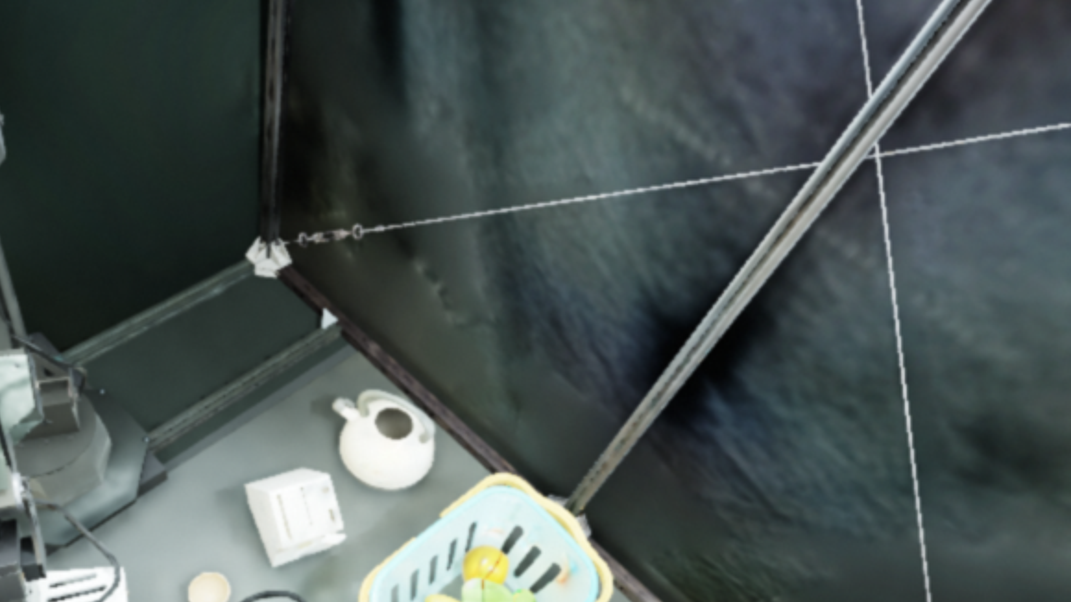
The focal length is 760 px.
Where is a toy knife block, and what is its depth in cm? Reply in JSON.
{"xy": [300, 495], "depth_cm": 82.8}
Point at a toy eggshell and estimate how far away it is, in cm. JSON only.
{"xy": [205, 584], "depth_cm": 86.8}
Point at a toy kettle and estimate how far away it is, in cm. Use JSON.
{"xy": [392, 453], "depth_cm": 96.4}
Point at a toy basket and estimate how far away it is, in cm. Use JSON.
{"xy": [549, 529], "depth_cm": 89.2}
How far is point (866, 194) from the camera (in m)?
0.56
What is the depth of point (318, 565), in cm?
92.2
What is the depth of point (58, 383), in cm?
78.2
